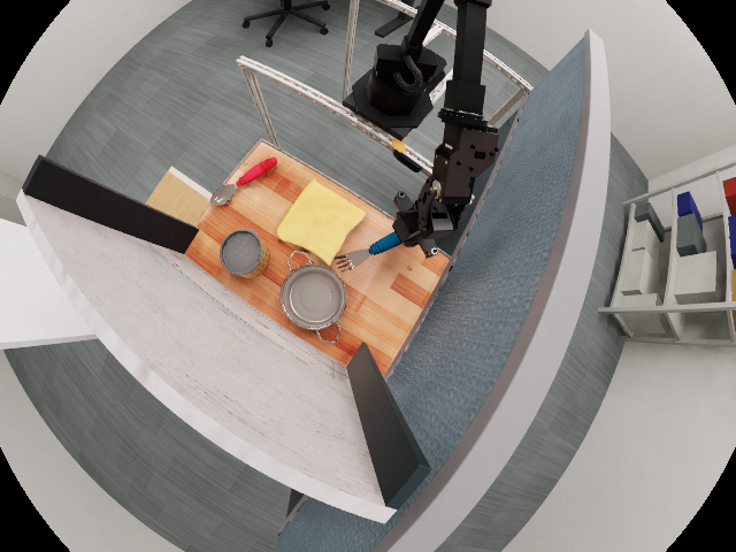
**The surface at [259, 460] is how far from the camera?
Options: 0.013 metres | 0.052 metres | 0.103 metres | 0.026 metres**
0.103 metres

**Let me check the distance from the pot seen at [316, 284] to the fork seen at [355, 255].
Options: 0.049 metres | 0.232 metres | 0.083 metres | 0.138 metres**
0.083 metres

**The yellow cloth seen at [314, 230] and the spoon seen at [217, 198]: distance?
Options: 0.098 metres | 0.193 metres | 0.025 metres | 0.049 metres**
0.193 metres

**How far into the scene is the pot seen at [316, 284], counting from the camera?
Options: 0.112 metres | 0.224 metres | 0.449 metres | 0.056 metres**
0.449 metres

